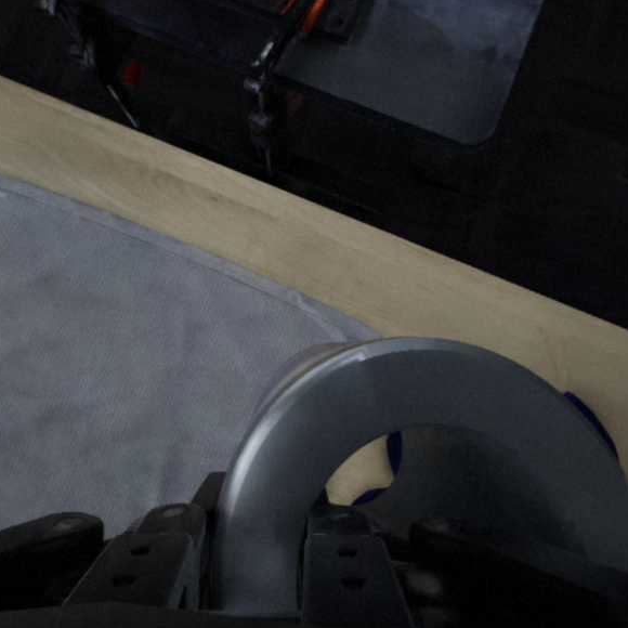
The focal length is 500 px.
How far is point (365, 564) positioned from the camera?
0.069 metres

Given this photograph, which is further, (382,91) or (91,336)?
(382,91)

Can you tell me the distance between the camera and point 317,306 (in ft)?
1.285

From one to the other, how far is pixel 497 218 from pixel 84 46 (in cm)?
108.6

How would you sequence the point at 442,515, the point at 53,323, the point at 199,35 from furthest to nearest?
the point at 199,35 > the point at 53,323 > the point at 442,515

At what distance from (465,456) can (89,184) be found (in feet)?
1.175

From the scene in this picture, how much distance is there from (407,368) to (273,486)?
0.036 meters

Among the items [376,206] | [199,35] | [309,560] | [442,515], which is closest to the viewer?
[309,560]

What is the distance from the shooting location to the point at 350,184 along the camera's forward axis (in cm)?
119.2

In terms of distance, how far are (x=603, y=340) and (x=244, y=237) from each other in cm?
28.9

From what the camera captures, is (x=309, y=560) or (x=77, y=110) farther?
(x=77, y=110)

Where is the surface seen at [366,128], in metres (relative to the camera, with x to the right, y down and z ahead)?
(0.138, -0.491, 1.300)

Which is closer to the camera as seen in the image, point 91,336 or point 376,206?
point 91,336

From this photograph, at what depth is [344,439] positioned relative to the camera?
104 mm

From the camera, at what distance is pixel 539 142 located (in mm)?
1318

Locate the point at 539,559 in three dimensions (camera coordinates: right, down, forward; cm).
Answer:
(3.4, 3.7, 8.2)

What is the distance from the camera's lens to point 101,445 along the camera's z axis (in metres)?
0.377

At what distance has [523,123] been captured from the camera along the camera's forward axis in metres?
1.320

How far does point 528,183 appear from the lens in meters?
1.309

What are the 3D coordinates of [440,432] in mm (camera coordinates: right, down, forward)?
(42, 39, 175)

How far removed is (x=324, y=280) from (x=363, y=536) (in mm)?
322

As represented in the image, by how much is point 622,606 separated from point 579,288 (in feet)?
4.535

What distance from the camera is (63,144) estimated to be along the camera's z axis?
1.293 ft
